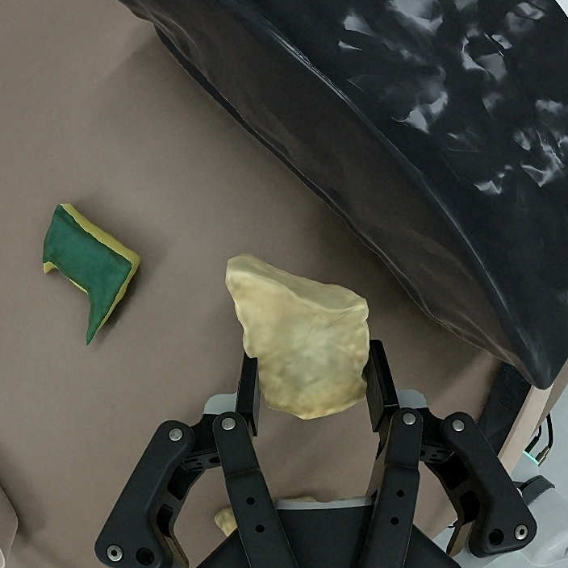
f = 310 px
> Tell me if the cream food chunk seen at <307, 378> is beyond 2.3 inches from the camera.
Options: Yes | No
Yes
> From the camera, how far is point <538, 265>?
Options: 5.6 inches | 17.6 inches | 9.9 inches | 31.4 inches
5.6 inches
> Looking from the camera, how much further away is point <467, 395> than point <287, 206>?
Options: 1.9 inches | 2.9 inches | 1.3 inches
1.9 inches
